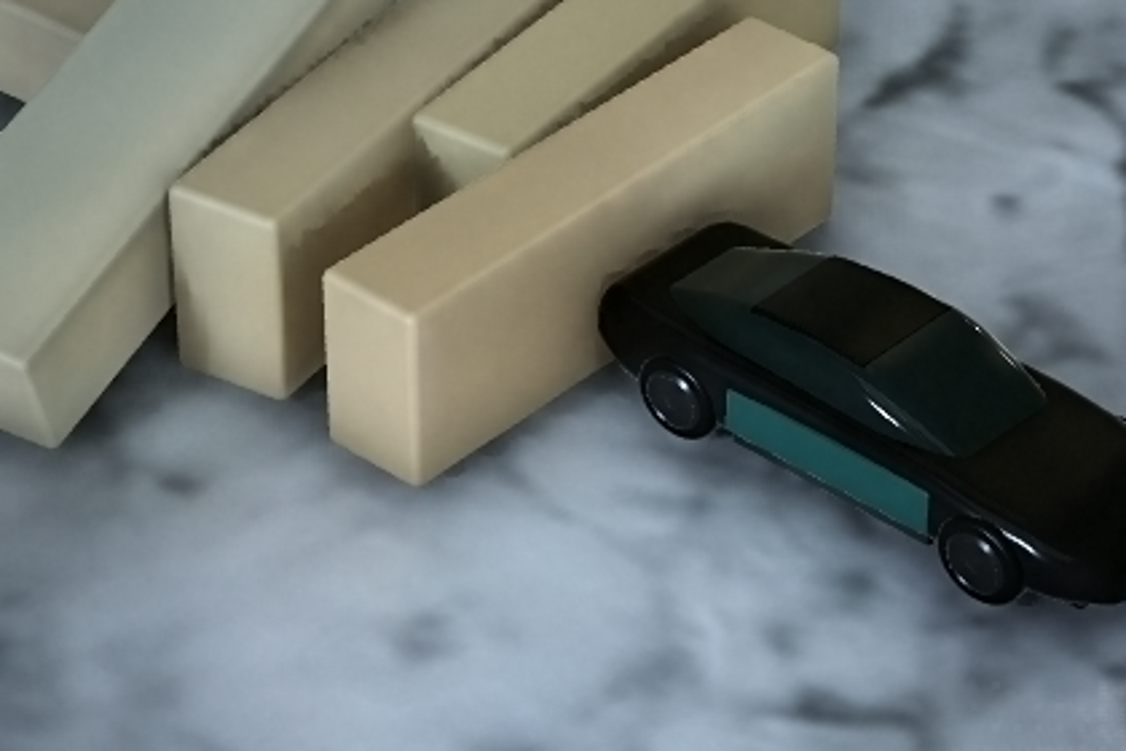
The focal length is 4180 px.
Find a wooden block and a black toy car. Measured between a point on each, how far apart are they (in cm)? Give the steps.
Wooden block: pixel (526, 264), depth ≈ 46.2 cm
Black toy car: pixel (886, 360), depth ≈ 45.4 cm
Gap in the image plane ≈ 4.1 cm
Depth gap = 46.2 − 45.4 = 0.8 cm
Total distance = √(gap in the image plane² + depth gap²) = √(4.1² + 0.8²) = 4.2 cm
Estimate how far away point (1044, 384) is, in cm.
45.9
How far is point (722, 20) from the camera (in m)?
0.510
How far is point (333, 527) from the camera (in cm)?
45.8
